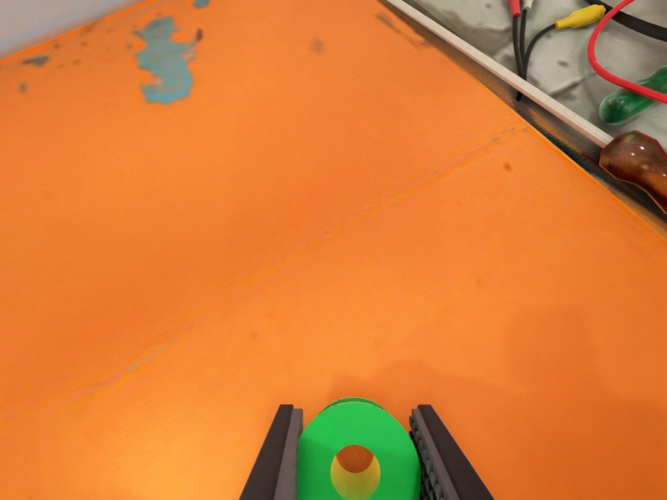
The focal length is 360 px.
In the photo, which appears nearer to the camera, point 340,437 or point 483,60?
point 340,437

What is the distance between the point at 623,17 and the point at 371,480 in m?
0.301

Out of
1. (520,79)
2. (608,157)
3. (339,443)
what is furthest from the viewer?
(520,79)

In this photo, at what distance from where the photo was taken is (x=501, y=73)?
0.210 m

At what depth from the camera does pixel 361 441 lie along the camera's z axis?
96 millimetres

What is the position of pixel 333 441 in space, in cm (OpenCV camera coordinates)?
(0.0, 5.2, 9.6)

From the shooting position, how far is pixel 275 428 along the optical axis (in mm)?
99

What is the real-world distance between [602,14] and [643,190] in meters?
0.134

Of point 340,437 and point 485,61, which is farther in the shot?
point 485,61

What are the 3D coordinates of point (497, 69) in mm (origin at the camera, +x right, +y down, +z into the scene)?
(97, -107, 211)

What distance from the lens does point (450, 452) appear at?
8.8cm

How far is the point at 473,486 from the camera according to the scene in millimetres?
77

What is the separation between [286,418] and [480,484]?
5.2cm

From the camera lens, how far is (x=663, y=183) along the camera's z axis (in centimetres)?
17.2

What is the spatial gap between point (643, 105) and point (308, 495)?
24.3 cm

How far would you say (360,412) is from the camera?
0.323ft

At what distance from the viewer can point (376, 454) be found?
0.095 meters
